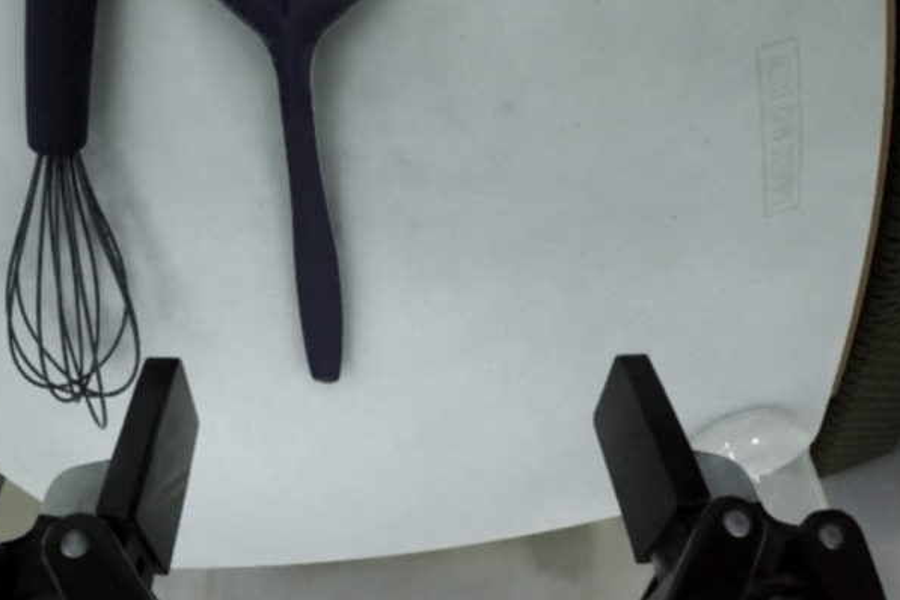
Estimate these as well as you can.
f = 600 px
Query: How far must the arm move sideways so the gripper is aligned with the spot at (8, 193)? Reply in plain English.
Result: Lining my fingers up with the spot at (8, 193) takes a sideways move of 15.6 cm to the left.
Query: If we only count the gripper's forward direction, how far is the spot at (8, 193) from the fingertips? Reply in plain English.
Result: Only counting the approach direction, the spot at (8, 193) is forward of the fingertip plane by 10.2 cm.
